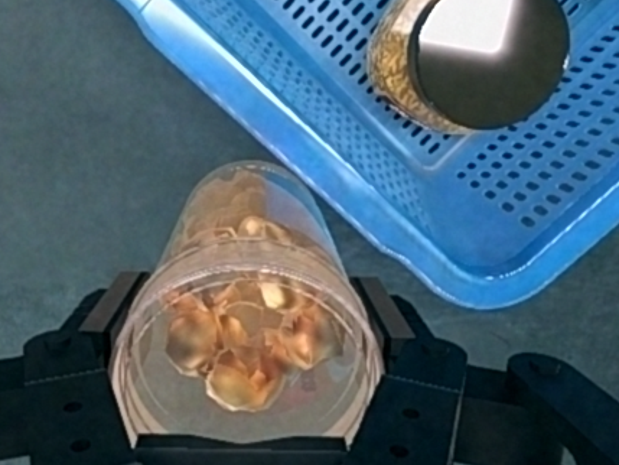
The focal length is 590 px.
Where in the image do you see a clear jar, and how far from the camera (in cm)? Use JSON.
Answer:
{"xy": [257, 214], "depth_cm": 14.5}

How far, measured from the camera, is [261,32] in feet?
1.050

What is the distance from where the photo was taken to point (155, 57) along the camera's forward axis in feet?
1.097

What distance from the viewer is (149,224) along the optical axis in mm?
363

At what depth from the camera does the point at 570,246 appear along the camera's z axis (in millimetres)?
272

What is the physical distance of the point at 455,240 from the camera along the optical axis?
0.298 metres

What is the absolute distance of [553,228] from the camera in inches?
10.79

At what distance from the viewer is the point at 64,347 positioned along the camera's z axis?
0.351 feet

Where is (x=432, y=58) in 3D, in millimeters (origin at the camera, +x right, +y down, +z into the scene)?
(50, -73, 248)

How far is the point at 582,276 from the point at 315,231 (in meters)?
0.301

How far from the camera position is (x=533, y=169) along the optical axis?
307 millimetres

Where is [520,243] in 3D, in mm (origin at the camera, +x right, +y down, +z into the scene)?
(96, 4, 283)
